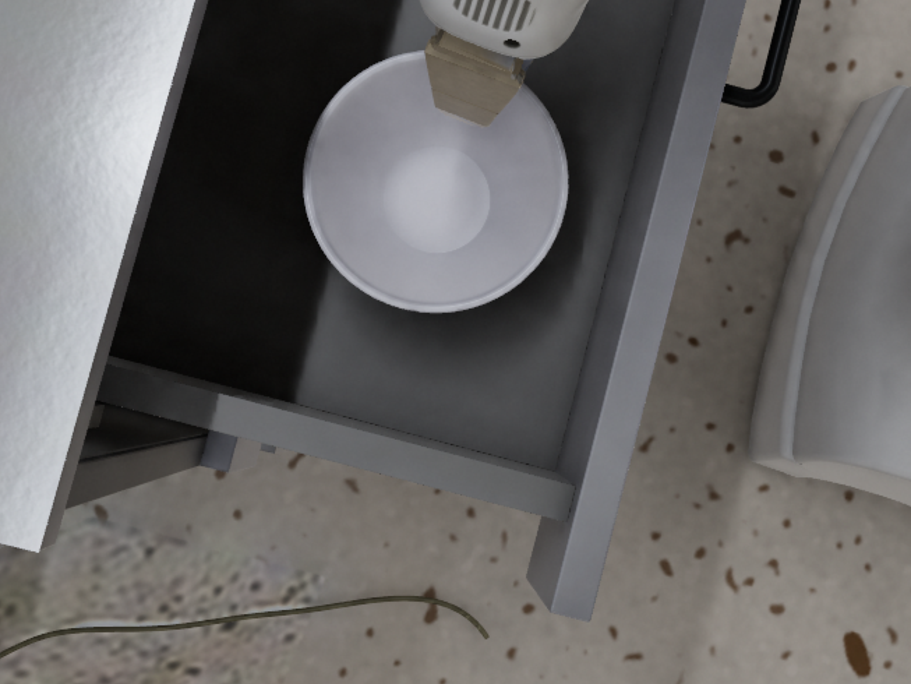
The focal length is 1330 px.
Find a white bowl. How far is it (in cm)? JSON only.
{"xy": [435, 219], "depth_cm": 70.6}
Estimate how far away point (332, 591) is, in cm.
126.2
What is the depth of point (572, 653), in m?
1.268
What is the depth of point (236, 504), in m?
1.264
